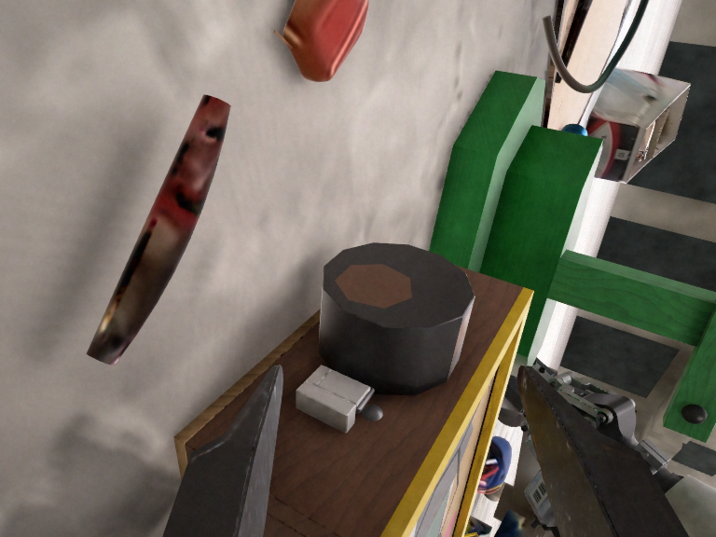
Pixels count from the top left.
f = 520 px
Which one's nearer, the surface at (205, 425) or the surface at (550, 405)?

surface at (550, 405)

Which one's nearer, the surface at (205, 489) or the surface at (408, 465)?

surface at (205, 489)

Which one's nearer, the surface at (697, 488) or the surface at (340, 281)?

surface at (340, 281)

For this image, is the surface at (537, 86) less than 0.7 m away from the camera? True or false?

true

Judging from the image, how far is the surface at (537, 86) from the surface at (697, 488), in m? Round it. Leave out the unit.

0.28

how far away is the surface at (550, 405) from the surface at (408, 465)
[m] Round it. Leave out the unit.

0.04

